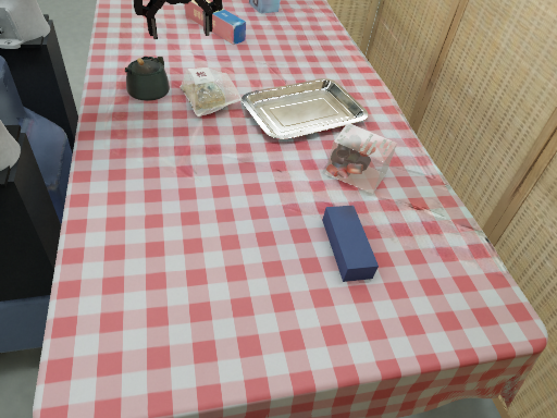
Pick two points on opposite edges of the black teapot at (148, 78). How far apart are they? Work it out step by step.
True size ≈ 8.6 cm
Edges: (126, 80), (167, 77)
Size in pixels = √((167 − 126)² + (80 − 77)²) = 41 px
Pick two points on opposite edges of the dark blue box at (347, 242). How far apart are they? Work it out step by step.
True size ≈ 5.8 cm
Edges: (331, 248), (366, 237)
Size in pixels = √((366 − 331)² + (248 − 237)²) = 37 px
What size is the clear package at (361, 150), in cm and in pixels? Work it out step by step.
True size ≈ 10.6 cm
Edges: (349, 183), (370, 131)
Size in pixels = √((370 − 349)² + (183 − 131)²) = 56 px
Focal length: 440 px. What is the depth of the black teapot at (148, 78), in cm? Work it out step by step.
Distance = focal length × true size / size in pixels = 440 × 8.6 / 41 = 92.3 cm
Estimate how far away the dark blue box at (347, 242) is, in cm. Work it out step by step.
Distance = focal length × true size / size in pixels = 440 × 5.8 / 37 = 69.0 cm
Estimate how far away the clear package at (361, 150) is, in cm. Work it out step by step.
Distance = focal length × true size / size in pixels = 440 × 10.6 / 56 = 83.3 cm
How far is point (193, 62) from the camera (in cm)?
110.7
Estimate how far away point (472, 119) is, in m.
1.263
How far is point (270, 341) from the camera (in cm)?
61.1
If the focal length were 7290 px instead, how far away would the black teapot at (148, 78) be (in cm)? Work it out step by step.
Distance = focal length × true size / size in pixels = 7290 × 8.6 / 41 = 1529.1 cm
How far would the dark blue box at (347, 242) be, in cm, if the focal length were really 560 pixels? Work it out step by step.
Distance = focal length × true size / size in pixels = 560 × 5.8 / 37 = 87.8 cm
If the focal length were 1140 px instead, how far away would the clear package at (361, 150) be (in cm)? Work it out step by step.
Distance = focal length × true size / size in pixels = 1140 × 10.6 / 56 = 215.8 cm
